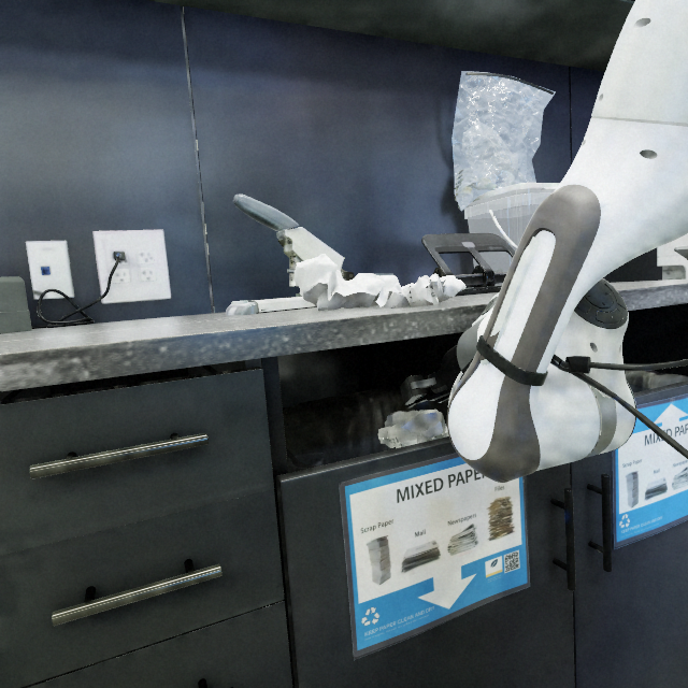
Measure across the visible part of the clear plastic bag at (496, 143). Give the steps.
Actual span ≈ 22.4 cm
Edges: (451, 137), (536, 150)
Span in pixels = √((536 - 451)² + (150 - 137)²) = 86 px
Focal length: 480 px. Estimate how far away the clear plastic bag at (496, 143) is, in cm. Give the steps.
Distance from the camera = focal length · actual span / span in pixels = 480 · 22.4 / 86 = 125.0 cm
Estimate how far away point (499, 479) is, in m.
0.431
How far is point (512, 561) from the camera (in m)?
0.706
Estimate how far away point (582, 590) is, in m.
0.778
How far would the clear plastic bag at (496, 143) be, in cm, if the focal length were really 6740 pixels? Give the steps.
Distance from the camera = focal length · actual span / span in pixels = 6740 · 22.4 / 86 = 1755.5 cm
